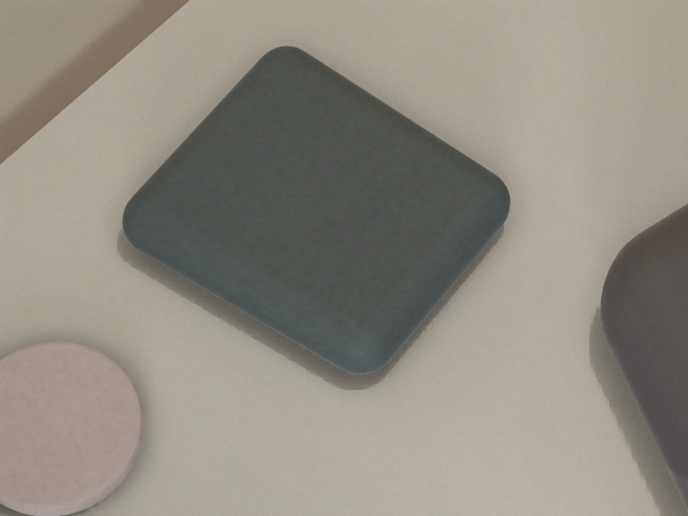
How far from the camera would you say the flat grey-green case at (x=318, y=190) is? Maybe 669 millimeters.
How far away from the viewer does the surface at (x=281, y=78) sit? That's 693 millimeters.
depth from camera for the surface at (x=372, y=111) 685 millimeters from the camera.
Give an estimate of the distance between the flat grey-green case at (x=318, y=190) and the surface at (x=249, y=71). Estimated: 64 millimeters.
What depth does the camera see the surface at (x=280, y=146) at? Around 678 millimeters.
Estimate the camera's range to the surface at (x=388, y=162). Roughly 675 millimeters from the viewpoint.
